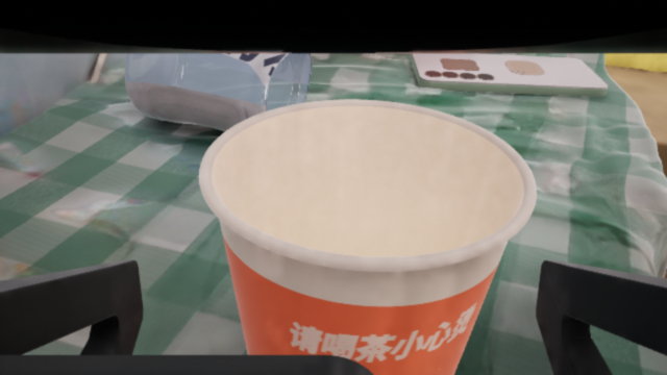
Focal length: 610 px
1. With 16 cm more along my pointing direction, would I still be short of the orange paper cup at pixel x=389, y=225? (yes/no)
no
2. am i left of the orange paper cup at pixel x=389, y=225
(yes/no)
yes
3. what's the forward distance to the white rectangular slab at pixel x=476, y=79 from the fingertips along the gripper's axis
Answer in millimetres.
397
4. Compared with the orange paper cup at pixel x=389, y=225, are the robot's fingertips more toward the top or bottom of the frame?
bottom
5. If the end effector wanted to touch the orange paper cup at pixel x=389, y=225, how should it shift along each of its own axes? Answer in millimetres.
right 19, then down 21, then forward 84
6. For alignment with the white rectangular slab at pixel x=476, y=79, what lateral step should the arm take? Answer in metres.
right 0.121
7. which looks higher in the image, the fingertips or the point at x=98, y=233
the point at x=98, y=233
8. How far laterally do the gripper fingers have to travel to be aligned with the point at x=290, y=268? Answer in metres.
left 0.011
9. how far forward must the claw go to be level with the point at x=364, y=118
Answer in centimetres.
8.3
